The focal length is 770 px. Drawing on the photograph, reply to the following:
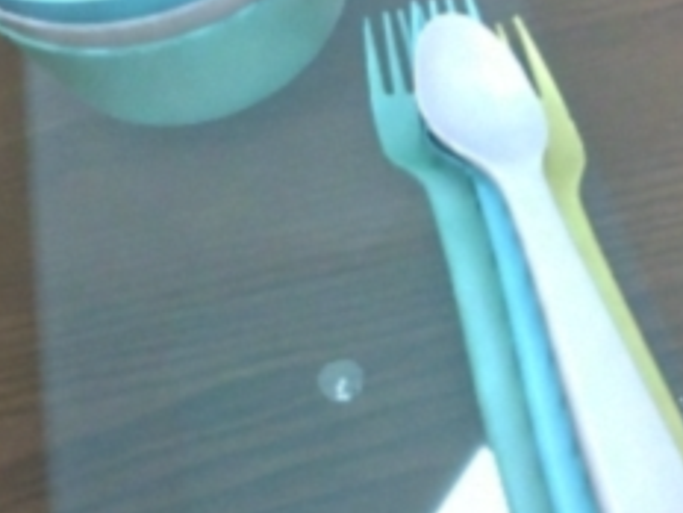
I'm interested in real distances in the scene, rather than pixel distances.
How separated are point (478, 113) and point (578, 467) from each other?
9.5 cm

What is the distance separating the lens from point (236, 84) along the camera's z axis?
0.708ft

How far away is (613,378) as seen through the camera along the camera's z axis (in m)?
0.159

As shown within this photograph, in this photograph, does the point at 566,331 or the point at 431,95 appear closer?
the point at 566,331

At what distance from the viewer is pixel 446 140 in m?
0.192

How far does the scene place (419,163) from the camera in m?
0.212

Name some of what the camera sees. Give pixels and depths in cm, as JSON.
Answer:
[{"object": "white spoon", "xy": [602, 408], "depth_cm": 15.5}, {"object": "pink bowl", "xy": [133, 36], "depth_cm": 18.8}]

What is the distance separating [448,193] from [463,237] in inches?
0.53

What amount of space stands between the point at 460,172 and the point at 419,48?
0.034 metres

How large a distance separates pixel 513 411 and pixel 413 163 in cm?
7.4

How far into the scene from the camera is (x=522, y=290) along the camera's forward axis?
0.178 m

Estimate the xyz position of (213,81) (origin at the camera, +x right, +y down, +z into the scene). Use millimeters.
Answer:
(-34, -46, 210)

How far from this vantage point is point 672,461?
0.151m

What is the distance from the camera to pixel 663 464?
150 mm

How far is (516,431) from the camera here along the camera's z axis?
17.1 cm

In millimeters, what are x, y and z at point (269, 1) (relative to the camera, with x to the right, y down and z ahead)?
(-18, -61, 192)
